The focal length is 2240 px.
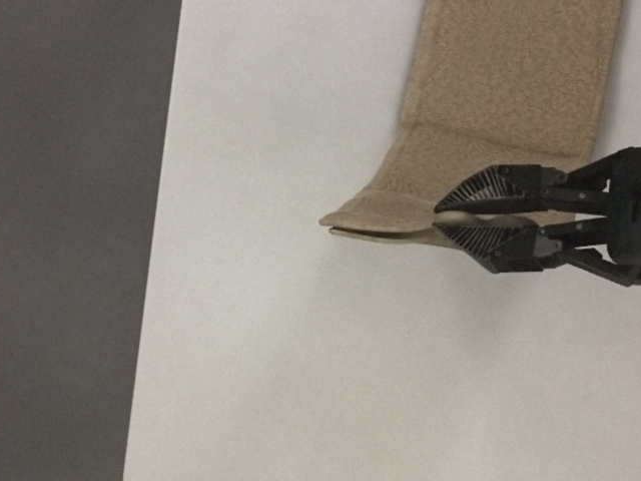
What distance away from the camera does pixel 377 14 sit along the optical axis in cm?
199.1

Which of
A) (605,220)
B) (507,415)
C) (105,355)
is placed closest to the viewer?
(605,220)

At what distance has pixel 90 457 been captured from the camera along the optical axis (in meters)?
2.677

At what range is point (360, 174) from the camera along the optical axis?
6.367ft

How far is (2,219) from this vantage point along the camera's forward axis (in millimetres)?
2785

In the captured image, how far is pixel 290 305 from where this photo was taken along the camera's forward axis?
6.246ft

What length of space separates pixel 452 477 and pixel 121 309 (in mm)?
963

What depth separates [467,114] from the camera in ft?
6.359

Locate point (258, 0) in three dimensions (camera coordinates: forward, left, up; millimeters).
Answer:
(2001, 55, 214)

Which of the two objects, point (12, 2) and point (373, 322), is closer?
point (373, 322)

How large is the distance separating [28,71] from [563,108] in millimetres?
1087

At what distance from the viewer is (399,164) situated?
1.822m

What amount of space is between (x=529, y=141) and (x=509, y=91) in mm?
50

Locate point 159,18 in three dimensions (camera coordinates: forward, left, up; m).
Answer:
(2.866, 0.206, 0.284)

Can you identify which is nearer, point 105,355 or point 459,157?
point 459,157

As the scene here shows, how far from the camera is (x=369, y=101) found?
6.442ft

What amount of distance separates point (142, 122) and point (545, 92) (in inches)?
38.16

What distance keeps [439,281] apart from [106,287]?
918 millimetres

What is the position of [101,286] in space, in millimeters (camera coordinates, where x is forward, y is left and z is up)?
(2749, 269, -56)

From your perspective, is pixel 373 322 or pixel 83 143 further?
pixel 83 143

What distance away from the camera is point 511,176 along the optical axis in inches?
60.11

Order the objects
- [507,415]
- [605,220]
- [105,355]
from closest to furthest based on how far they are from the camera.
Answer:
[605,220], [507,415], [105,355]

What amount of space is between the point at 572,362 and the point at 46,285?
103.5 cm
